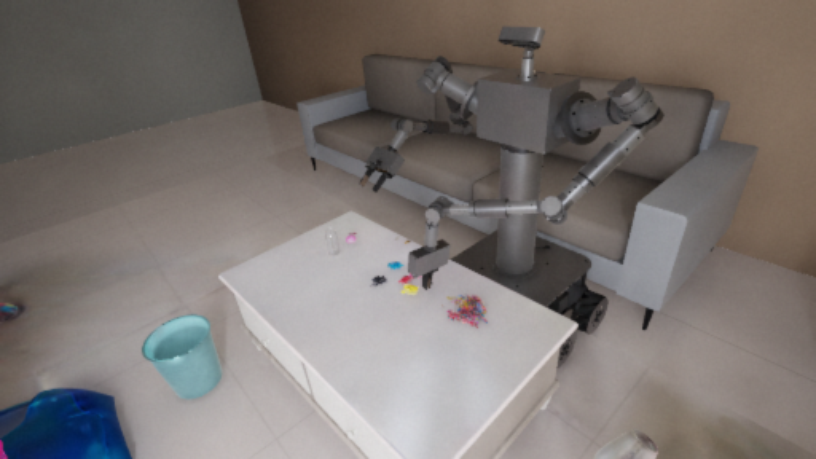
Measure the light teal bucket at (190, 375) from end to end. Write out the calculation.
Actual span ~ 34.2 cm
Endpoints: (163, 323), (216, 385)
Span in the image = sqrt((216 - 163)**2 + (385 - 323)**2) = 82 px
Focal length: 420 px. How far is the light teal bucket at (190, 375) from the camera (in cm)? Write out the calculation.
Depth = focal length * actual span / span in the image = 420 * 34.2 / 82 = 175.2 cm
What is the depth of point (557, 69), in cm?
263.7
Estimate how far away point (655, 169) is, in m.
2.074
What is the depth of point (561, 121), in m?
1.305
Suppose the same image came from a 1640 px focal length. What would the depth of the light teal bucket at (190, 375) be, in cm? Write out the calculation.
Depth = focal length * actual span / span in the image = 1640 * 34.2 / 82 = 684.0 cm
